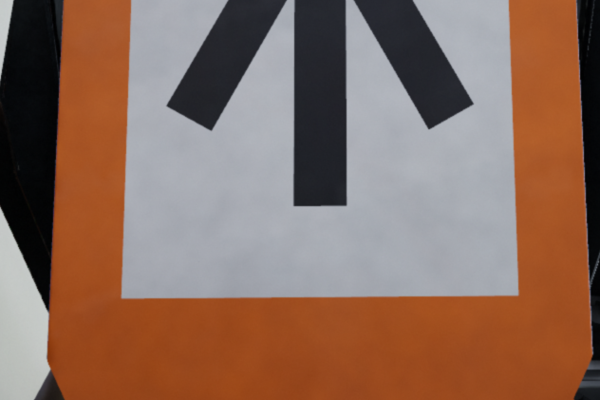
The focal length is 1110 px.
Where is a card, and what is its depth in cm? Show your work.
Location: (289, 347)
Edges: (60, 47), (579, 47)
Apparent span = 579 - 60 = 519 px
Physical span ~ 6.0 cm
Depth = focal length * physical span / apparent span = 1110 * 6.0 / 519 = 12.8 cm
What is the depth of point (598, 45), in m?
0.135
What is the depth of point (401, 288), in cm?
12.4
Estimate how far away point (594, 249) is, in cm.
15.6
